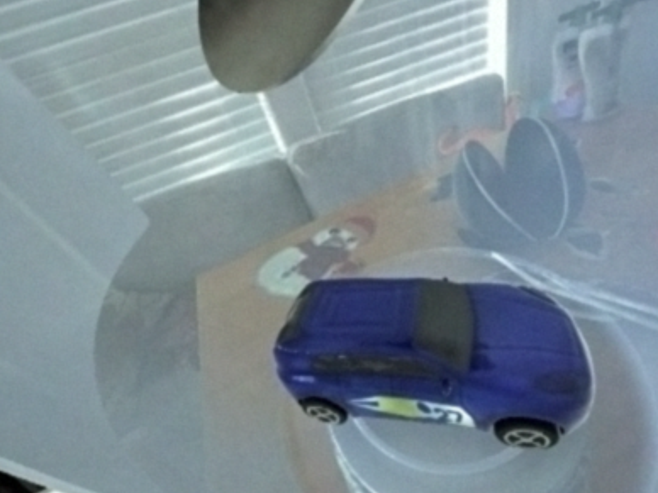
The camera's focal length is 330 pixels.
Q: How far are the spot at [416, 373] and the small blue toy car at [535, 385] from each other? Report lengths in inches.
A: 0.8
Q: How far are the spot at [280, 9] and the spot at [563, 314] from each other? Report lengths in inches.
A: 3.0
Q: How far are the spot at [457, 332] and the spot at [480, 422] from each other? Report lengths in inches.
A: 0.7
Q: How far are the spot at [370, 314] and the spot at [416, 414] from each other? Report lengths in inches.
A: 0.9
